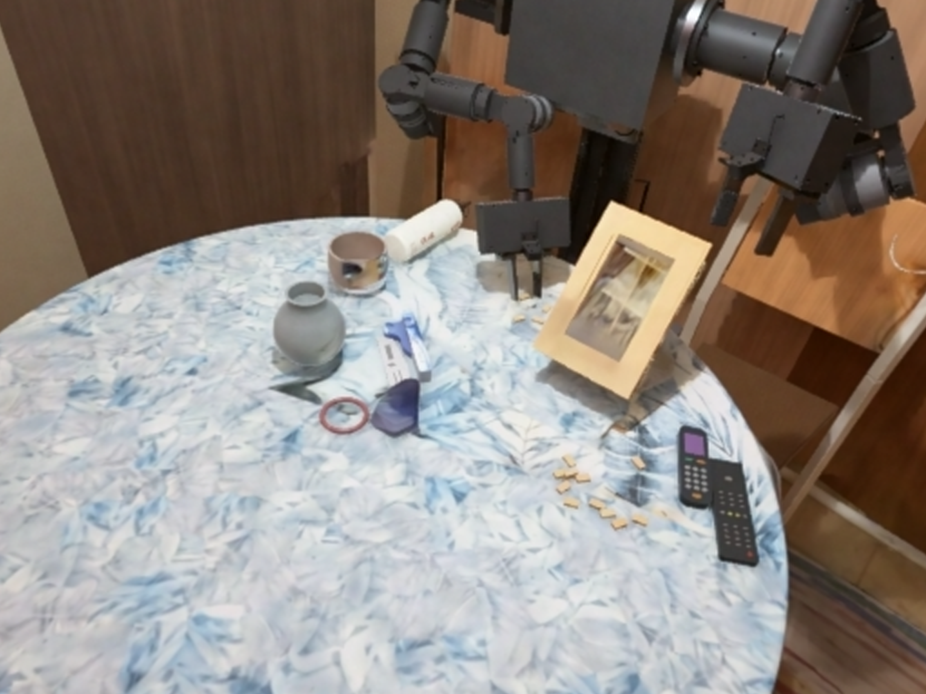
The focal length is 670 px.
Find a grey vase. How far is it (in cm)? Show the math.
Location: (310, 343)
Endpoints: (308, 280), (308, 366)
Span in pixels = 366 - 280 = 86 px
True span ≈ 12.4 cm
Depth = focal length · true span / span in pixels = 670 · 12.4 / 86 = 96.6 cm
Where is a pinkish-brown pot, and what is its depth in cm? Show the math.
Location: (357, 258)
Endpoints: (326, 261), (389, 261)
Span in pixels = 389 - 326 = 63 px
True span ≈ 10.4 cm
Depth = focal length · true span / span in pixels = 670 · 10.4 / 63 = 110.6 cm
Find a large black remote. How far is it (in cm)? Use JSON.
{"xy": [738, 524], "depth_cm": 87.4}
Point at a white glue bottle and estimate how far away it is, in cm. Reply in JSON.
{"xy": [412, 241], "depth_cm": 122.2}
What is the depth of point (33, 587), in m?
0.72
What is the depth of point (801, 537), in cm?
178.4
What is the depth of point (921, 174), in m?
1.46
